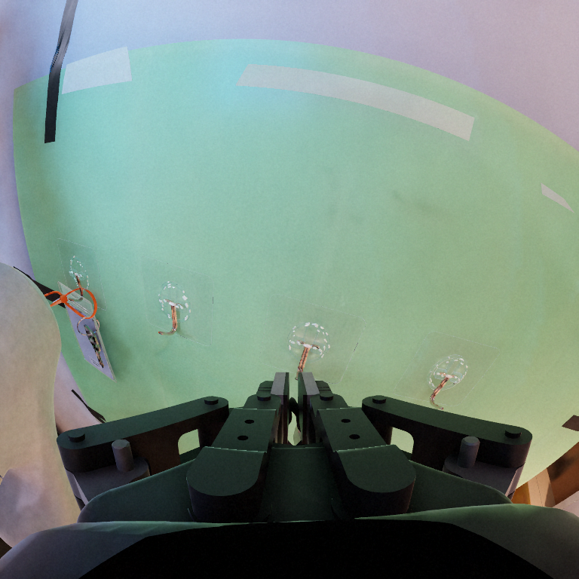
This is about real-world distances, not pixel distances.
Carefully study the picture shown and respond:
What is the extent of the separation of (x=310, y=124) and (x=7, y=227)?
347 millimetres

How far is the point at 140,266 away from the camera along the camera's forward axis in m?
0.17

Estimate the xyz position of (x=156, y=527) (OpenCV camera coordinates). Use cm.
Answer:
(-0.8, 1.4, 1.1)

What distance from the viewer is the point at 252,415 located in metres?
0.07

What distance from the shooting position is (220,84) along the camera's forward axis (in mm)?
109

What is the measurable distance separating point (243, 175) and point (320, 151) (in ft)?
0.13

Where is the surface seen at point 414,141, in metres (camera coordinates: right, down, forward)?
(0.055, -0.065, 0.105)

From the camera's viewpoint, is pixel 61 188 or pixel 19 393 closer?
pixel 19 393

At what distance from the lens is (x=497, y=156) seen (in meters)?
0.10

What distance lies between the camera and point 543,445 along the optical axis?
0.18 meters

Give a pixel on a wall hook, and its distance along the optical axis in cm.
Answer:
[182,306], 17.5 cm

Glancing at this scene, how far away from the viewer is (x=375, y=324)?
0.15 metres

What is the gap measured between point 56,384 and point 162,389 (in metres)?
0.34

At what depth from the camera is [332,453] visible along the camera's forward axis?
52mm

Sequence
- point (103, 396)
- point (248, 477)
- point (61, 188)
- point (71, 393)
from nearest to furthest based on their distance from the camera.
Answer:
point (248, 477), point (61, 188), point (103, 396), point (71, 393)

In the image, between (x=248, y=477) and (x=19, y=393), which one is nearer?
(x=248, y=477)

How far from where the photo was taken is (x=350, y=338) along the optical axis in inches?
6.46

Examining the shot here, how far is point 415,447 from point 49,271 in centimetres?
31.6
